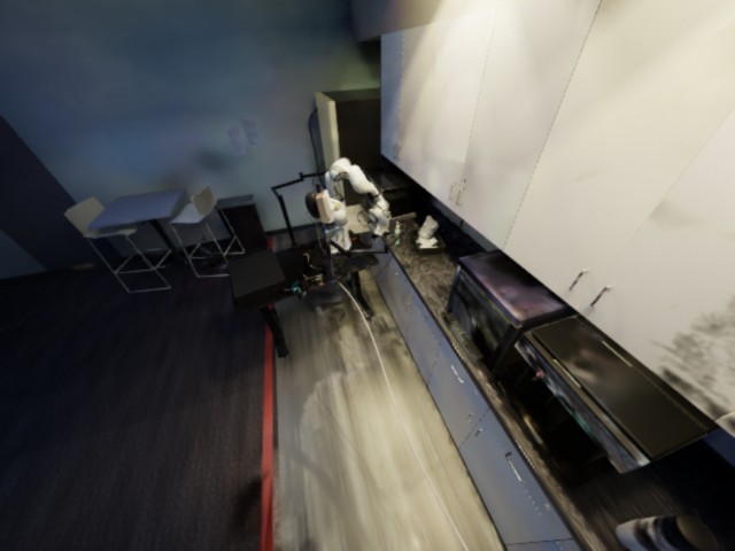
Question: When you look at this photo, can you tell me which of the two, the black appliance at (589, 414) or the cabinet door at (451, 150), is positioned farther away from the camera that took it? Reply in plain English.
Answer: Depth comparison of the black appliance at (589, 414) and the cabinet door at (451, 150): the farther is the cabinet door.

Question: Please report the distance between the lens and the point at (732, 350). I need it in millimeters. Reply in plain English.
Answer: The point at (732, 350) lies at roughly 614 millimeters from the camera.

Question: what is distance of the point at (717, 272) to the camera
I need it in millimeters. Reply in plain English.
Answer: From the lens, the point at (717, 272) is about 609 millimeters away.

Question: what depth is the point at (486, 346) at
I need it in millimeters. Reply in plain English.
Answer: The camera is separated from the point at (486, 346) by 1240 millimeters.

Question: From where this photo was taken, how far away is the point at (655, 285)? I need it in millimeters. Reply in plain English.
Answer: Measured from the camera, the point at (655, 285) is 727 millimeters away.

